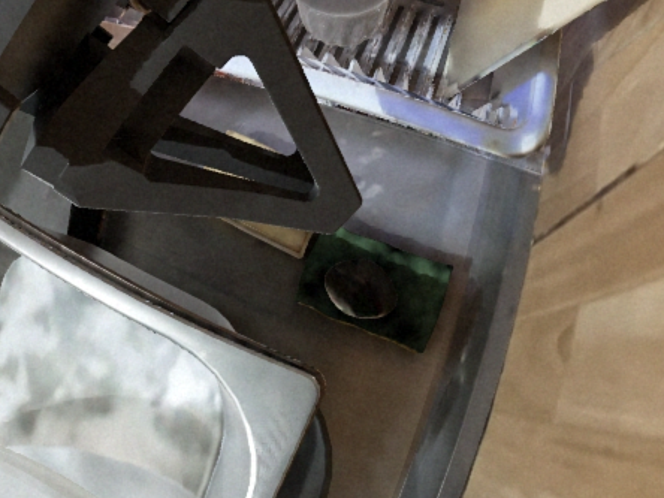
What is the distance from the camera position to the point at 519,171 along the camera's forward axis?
342 millimetres

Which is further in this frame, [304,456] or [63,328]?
[304,456]

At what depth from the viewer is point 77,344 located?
0.272 meters

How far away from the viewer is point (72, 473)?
0.251m

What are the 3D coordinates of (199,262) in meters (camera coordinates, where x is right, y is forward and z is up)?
(-0.101, 0.351, -0.011)

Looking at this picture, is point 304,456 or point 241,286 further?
point 304,456

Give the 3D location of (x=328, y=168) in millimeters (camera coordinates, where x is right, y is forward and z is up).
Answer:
(-1, 125, 22)

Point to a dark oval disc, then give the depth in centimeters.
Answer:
[356, 283], 30.8 centimeters

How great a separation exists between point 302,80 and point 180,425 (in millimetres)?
227

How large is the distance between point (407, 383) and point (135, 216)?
9.76 inches

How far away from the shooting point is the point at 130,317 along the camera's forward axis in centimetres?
21.0

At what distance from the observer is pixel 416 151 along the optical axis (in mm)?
373

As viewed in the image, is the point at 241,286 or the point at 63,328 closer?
the point at 63,328

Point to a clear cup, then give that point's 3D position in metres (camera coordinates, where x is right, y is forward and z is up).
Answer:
(317, 24), at (-0.011, 0.342, 0.176)

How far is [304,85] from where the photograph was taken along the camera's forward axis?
4.16 inches

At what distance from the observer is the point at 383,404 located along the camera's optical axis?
1.066ft

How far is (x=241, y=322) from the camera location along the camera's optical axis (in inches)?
13.39

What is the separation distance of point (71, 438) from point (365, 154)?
0.302m

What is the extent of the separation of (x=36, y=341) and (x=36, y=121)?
23.5 centimetres
